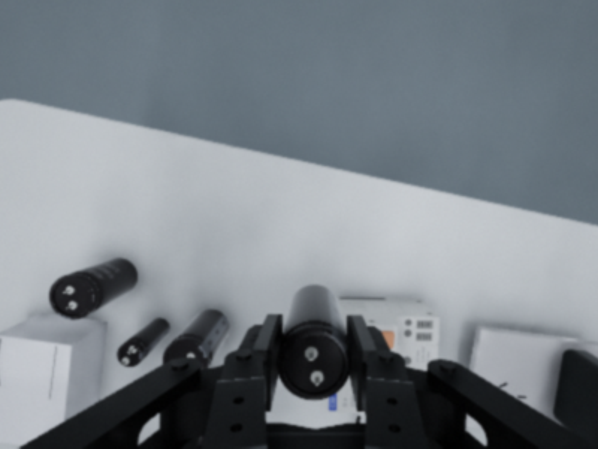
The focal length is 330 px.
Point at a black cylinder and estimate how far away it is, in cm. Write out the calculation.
Pixel: (311, 315)
Edge pixels: (281, 342), (347, 342)
Span in pixels = 347 - 281 = 66 px
Actual span ≈ 2.7 cm
Depth = focal length * actual span / span in pixels = 330 * 2.7 / 66 = 13.5 cm
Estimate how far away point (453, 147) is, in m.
0.974
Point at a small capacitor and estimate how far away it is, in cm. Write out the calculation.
Pixel: (129, 353)
Edge pixels: (119, 364), (165, 318)
Span in pixels = sqrt((165 - 119)^2 + (364 - 318)^2) = 65 px
Actual span ≈ 4.6 cm
Depth = focal length * actual span / span in pixels = 330 * 4.6 / 65 = 23.4 cm
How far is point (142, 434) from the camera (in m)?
0.272
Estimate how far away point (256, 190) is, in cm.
25.9
